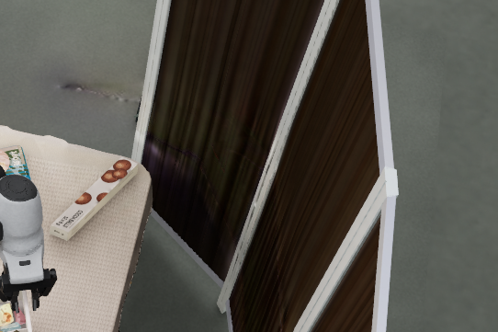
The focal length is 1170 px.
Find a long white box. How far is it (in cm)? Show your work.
Location: (101, 198)
Edge pixels: (55, 236), (133, 161)
Size in the image = sqrt((133 - 55)^2 + (236 - 161)^2) = 108 px
Actual size: about 25.9 cm
Depth = focal length * actual size / size in the image = 1170 * 25.9 / 108 = 280.6 cm
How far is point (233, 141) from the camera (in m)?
2.782
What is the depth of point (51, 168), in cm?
280.1
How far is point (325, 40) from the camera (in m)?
2.185
